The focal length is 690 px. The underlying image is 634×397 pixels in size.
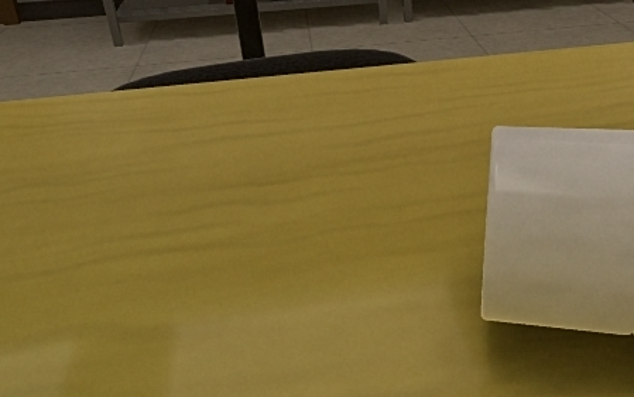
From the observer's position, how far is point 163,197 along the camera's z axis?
13.3 cm

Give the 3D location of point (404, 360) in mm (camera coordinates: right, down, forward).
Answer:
(12, 21, 89)

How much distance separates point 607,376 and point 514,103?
0.08 metres

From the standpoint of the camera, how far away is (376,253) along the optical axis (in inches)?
4.33

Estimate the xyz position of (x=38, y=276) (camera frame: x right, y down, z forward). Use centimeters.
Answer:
(-4.1, 1.2, 11.6)

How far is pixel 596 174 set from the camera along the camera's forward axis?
0.238ft

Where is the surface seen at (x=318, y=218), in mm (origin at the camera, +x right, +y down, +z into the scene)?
(1, 3, 121)

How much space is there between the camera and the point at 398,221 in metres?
0.12

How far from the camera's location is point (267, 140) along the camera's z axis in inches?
5.87

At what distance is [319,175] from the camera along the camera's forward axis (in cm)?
13.4

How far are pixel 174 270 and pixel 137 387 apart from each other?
2.4 centimetres

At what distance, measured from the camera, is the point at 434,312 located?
9.6cm

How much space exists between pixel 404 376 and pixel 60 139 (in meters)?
0.10

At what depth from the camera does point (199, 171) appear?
0.14 m

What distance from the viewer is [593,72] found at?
165 millimetres
